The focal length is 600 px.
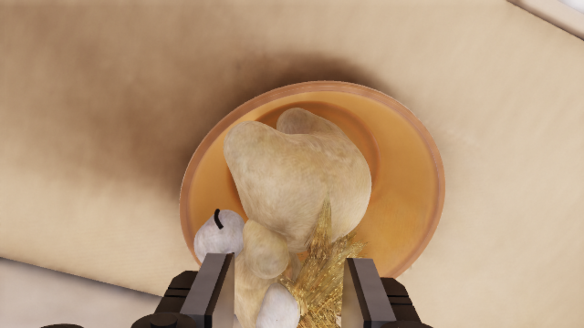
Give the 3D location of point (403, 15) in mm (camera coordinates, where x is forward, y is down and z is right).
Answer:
(182, -45, 34)

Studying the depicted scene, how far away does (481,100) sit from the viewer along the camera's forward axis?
19.9 cm

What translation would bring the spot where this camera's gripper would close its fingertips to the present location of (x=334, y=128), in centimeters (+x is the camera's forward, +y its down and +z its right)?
(2.8, -4.5, 1.4)

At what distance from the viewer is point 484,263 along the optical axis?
0.23m

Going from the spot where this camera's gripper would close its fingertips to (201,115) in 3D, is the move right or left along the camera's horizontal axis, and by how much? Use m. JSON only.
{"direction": "left", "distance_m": 0.028}

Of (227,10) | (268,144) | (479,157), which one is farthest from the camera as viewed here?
(479,157)

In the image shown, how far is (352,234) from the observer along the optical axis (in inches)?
8.06

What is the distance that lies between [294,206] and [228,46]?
0.191 ft

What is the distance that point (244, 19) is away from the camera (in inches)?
7.03

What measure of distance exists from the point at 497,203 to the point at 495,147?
0.02 metres

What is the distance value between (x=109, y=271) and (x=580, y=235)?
0.578 feet

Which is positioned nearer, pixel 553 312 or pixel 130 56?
pixel 130 56

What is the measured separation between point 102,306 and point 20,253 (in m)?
0.03

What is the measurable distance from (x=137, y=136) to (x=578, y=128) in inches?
5.85

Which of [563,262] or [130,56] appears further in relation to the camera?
[563,262]

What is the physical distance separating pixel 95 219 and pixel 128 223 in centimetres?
1.1

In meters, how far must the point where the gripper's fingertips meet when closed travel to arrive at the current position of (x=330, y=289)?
0.02

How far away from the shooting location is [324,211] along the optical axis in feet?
0.51

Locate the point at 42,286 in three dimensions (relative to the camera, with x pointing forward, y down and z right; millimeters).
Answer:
(202, 41, -83)

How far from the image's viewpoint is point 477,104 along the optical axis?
199mm

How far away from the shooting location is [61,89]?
181 mm

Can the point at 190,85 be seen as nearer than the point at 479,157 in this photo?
Yes

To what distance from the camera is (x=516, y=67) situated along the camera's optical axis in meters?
0.19

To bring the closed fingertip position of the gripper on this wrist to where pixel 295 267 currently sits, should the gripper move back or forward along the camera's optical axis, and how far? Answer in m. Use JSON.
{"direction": "forward", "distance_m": 0.022}

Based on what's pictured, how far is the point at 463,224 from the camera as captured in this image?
22.3 cm

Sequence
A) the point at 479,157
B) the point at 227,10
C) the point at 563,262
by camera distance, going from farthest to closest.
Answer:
the point at 563,262 > the point at 479,157 > the point at 227,10

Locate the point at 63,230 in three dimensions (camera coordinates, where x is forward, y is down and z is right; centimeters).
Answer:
(20.3, 2.2, -7.7)
